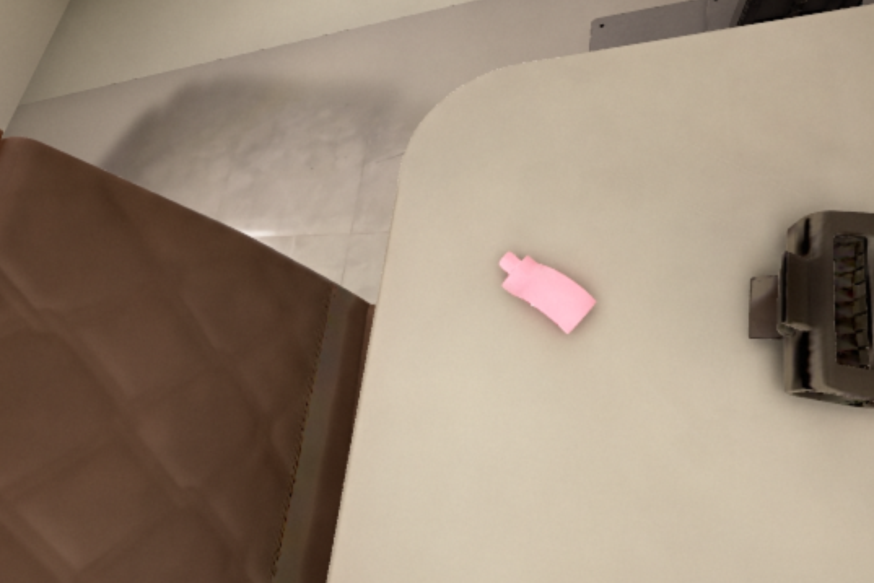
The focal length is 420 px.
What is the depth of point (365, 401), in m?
0.318
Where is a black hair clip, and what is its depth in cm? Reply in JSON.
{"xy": [809, 290], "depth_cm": 22.0}
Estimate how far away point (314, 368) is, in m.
0.589
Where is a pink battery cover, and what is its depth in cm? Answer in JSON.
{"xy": [567, 313], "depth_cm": 27.6}
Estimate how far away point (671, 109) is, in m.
0.309
